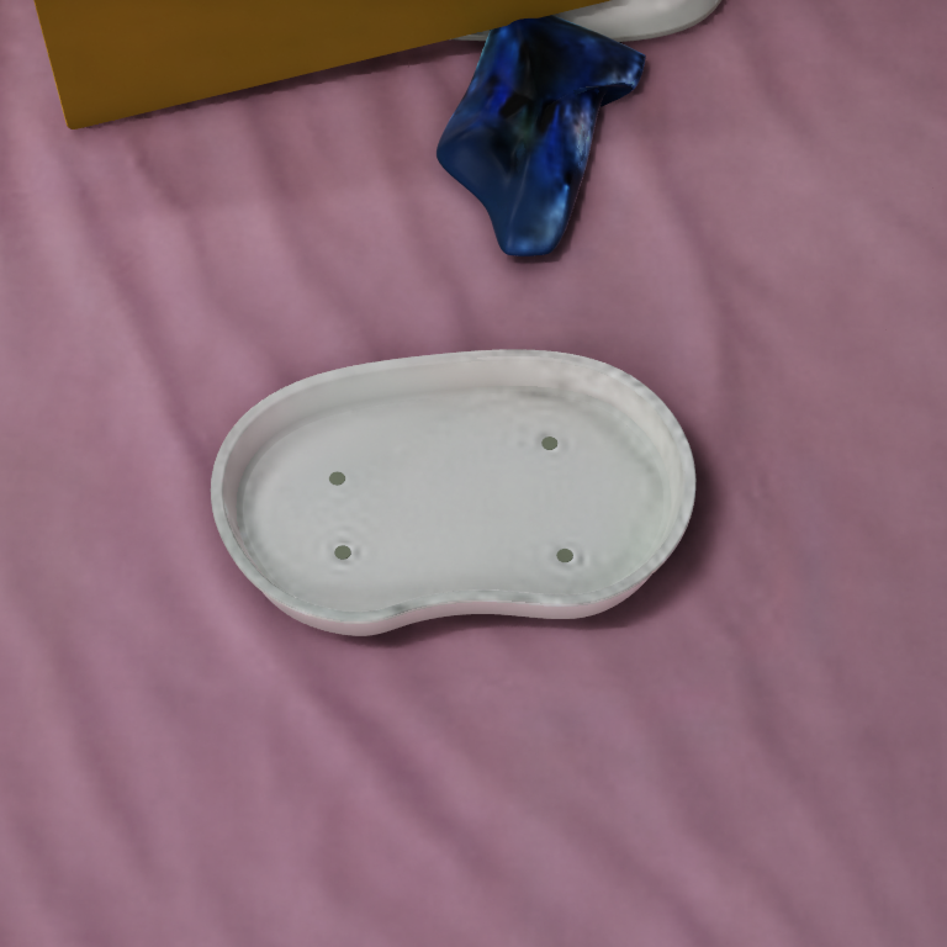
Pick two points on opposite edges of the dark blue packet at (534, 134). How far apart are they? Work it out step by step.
Physical size ≈ 5.6 cm
Edge pixels: (462, 98), (586, 160)
Apparent size = sqrt((586 - 462)^2 + (160 - 98)^2) = 139 px
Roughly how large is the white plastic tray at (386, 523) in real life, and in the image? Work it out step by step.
Physical size ≈ 17.0 cm
Edge pixels: (212, 510), (695, 470)
Apparent size = sqrt((695 - 212)^2 + (510 - 470)^2) = 485 px
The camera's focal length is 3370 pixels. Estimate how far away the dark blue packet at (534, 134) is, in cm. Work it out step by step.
Depth = focal length * physical size / apparent size = 3370 * 5.6 / 139 = 135.8 cm
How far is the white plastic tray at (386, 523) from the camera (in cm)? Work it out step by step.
Depth = focal length * physical size / apparent size = 3370 * 17.0 / 485 = 118.1 cm
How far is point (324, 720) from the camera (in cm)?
114.9
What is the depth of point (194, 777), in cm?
113.6
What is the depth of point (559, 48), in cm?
129.9
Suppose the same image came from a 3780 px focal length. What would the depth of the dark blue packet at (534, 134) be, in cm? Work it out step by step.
Depth = focal length * physical size / apparent size = 3780 * 5.6 / 139 = 152.3 cm
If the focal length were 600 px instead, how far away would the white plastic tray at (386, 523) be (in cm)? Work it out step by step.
Depth = focal length * physical size / apparent size = 600 * 17.0 / 485 = 21.0 cm
